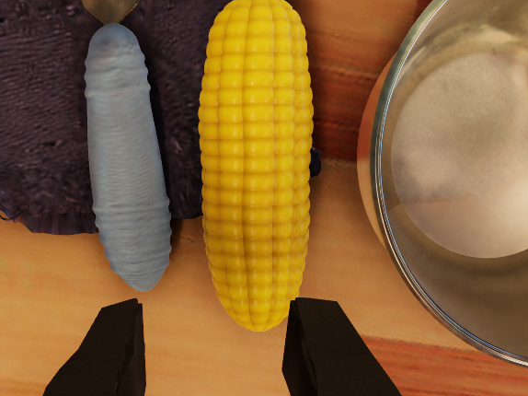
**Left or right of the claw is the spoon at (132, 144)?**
left

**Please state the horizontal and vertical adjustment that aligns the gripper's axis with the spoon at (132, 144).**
27 millimetres to the left; 33 millimetres up

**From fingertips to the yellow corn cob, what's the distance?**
53 millimetres

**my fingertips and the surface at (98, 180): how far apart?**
65 millimetres

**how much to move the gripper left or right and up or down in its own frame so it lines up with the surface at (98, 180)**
37 millimetres to the left; 22 millimetres up

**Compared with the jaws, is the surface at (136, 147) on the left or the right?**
left

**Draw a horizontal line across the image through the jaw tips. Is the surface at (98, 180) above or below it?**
above

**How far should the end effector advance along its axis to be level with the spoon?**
50 millimetres

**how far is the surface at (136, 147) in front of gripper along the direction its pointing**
50 millimetres

